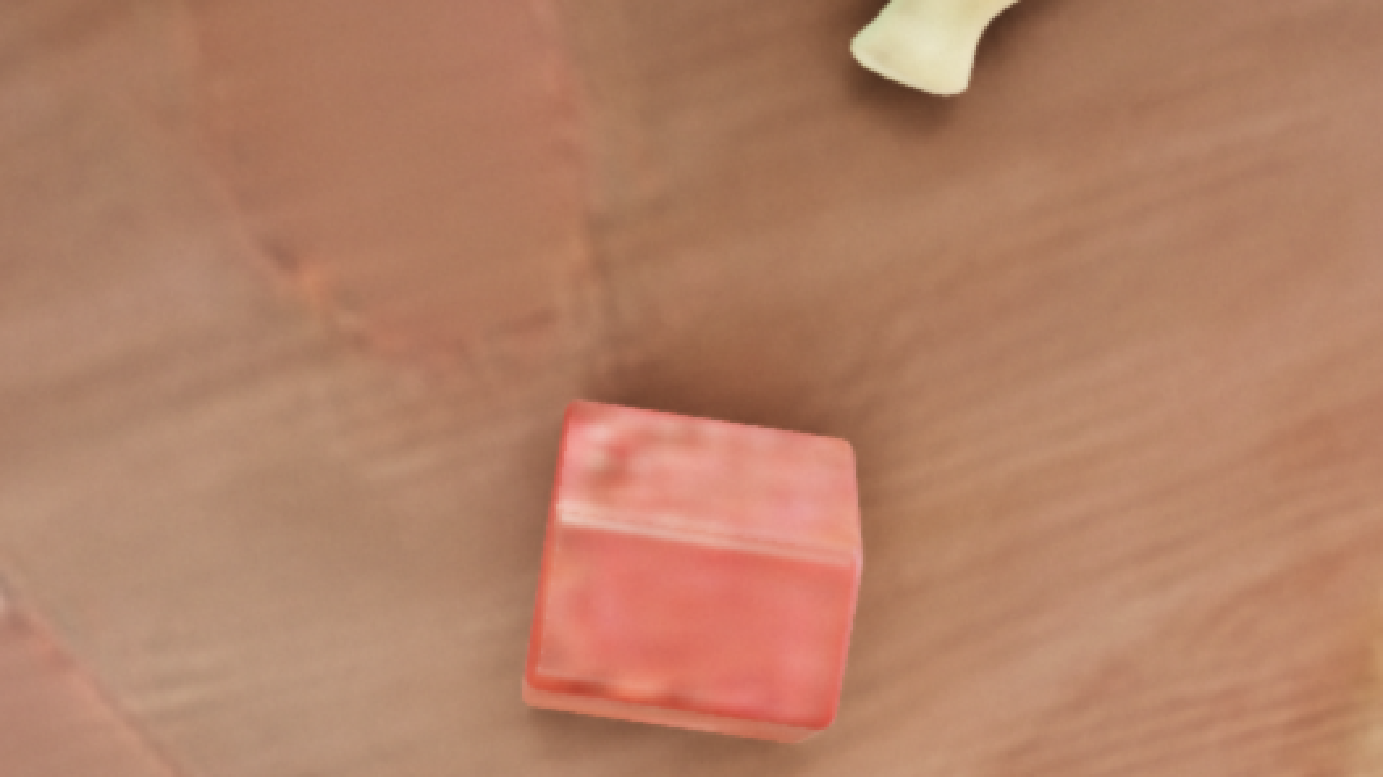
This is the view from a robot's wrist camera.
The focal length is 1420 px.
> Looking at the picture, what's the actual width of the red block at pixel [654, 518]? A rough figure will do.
4 centimetres wide.
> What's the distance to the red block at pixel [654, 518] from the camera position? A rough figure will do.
I'd estimate 17 centimetres.
